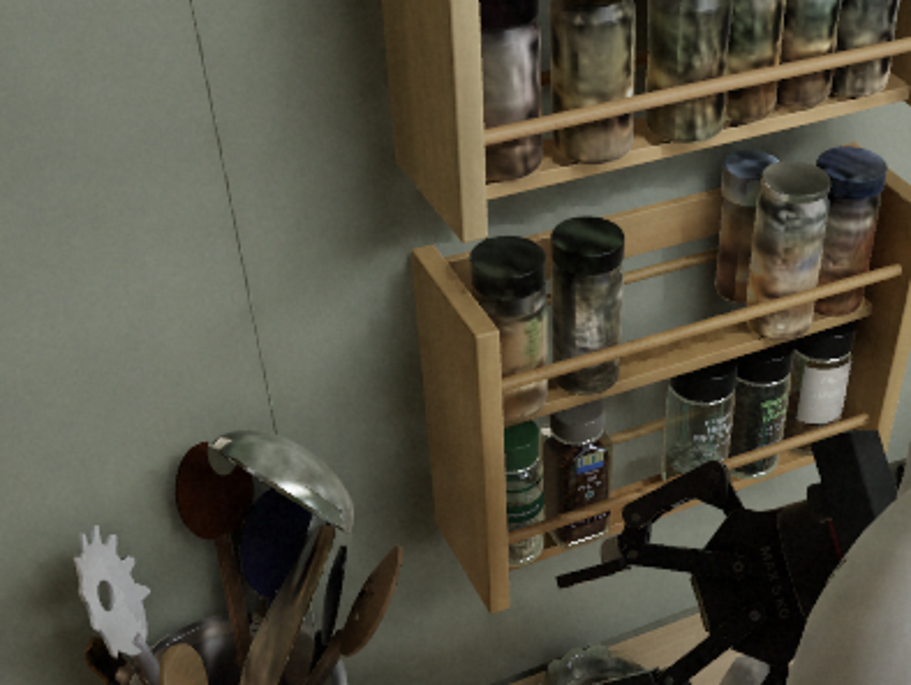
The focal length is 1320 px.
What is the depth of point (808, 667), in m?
0.272
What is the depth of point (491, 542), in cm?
84.0
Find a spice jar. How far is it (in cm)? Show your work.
Position in the image: (583, 49)
Endpoints: (550, 54), (635, 54)
Size in pixels = 635 − 550 = 85 px
Real size ≈ 4.5 cm
Depth = focal length × real size ÷ size in pixels = 1320 × 4.5 ÷ 85 = 69.9 cm
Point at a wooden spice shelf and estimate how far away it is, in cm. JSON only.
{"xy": [905, 258], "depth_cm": 87.3}
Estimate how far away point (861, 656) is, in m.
0.260
